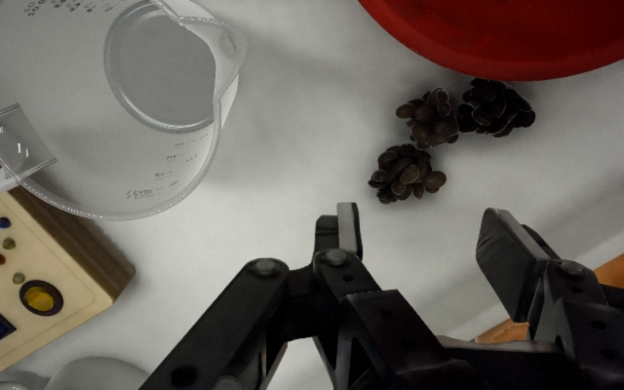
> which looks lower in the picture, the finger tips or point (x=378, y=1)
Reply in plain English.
The finger tips are lower in the picture.
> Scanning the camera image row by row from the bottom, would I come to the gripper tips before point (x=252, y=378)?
No.
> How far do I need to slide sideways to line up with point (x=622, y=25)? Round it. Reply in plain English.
For point (x=622, y=25): 8 cm to the right.
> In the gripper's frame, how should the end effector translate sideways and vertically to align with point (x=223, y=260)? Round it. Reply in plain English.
To center point (x=223, y=260) on the tool axis, the gripper moves 9 cm to the left and 7 cm down.
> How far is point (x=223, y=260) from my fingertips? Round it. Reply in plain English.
roughly 14 cm
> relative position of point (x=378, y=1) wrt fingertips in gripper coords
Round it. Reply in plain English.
Roughly 1 cm to the left, 8 cm up and 2 cm forward.
